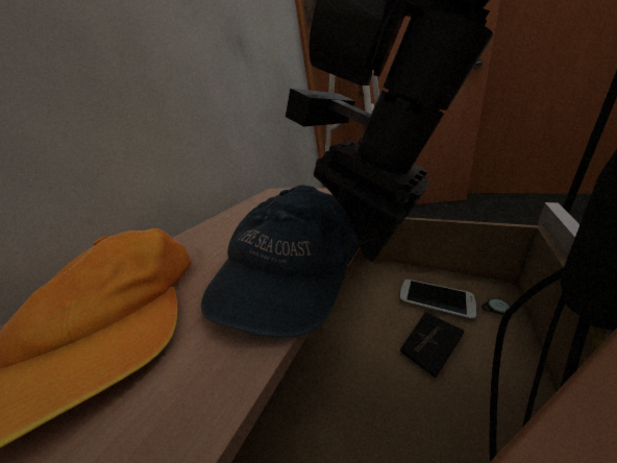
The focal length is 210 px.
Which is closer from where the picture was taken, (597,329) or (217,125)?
(597,329)

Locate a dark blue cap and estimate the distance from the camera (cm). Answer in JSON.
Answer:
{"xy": [293, 273], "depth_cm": 24.2}

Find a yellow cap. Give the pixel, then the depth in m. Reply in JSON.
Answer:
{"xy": [128, 320], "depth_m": 0.225}

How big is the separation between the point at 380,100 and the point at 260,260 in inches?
7.82

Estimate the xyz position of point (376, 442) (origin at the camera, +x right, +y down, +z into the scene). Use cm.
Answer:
(8.4, 25.5, 25.7)

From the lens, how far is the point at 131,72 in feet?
1.436

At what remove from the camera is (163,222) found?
520 mm

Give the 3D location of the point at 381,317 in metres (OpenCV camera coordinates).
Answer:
(0.143, 0.165, 0.404)

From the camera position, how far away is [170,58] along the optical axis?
19.38 inches

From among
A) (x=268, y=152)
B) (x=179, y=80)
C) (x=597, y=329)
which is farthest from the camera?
(x=268, y=152)

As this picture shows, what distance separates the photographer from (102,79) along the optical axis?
1.324 feet

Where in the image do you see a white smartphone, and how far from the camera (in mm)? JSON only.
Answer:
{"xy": [463, 299], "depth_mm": 394}

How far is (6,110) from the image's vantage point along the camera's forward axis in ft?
1.060

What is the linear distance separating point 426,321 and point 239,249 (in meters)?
0.344

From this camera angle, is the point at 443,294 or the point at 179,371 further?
the point at 443,294

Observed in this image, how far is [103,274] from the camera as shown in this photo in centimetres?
22.5

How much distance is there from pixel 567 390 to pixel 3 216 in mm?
612

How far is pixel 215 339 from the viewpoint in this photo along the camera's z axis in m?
0.213

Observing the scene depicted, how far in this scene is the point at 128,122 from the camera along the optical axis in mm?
443

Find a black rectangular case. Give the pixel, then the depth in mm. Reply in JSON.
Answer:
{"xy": [430, 349], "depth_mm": 329}

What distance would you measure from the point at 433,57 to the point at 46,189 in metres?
0.579
